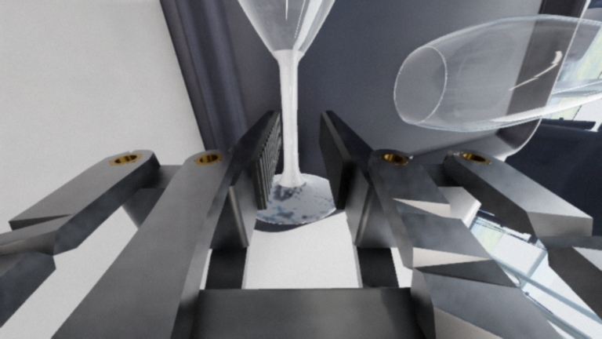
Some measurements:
How much distance separates the camera from the clear wine glass located at <461, 98>, in centimetres? Format: JSON
=> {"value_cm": 12}
Work out how far pixel <75, 299> is from the camera's viewpoint. [centimetres] Format: JSON
=> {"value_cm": 13}
does pixel <3, 67> exceed 20 cm in distance from the camera
Format: JSON
=> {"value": false}
